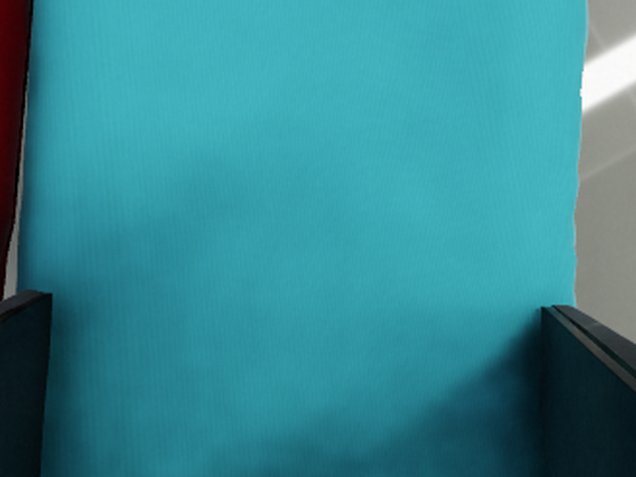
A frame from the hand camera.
**How far would I have to move to get from pixel (76,43) to pixel (505,194) in a straight line? Give it in mm. Tell me briefly.**
~77 millimetres

**Not the pixel distance, the real one: how far is pixel (74,294) from pixel (74,280)? Give it in mm. Tell me briefly.**
It comes to 2 millimetres.

**In this picture, how far from the camera is pixel (62,425)? Give it in mm. Tell me briefly.**
Close to 135 millimetres.

**Can you tell if pixel (76,43) is more than 200 millimetres away from the camera? Write 1 for yes and 0 for no.**
0

